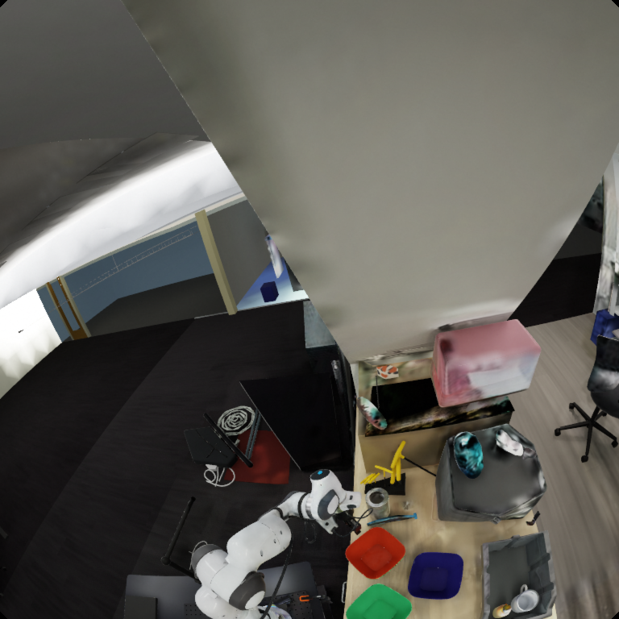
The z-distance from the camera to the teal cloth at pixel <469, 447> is 91cm.
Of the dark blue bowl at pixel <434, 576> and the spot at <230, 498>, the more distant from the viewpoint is the spot at <230, 498>.
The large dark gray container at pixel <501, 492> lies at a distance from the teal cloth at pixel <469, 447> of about 23cm.
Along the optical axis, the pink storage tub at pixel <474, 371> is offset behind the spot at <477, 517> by 26cm.
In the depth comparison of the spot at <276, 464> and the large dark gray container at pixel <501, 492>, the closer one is the large dark gray container at pixel <501, 492>.
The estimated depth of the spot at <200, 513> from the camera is 206cm.
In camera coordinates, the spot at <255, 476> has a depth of 236cm.
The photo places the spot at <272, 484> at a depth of 226cm.
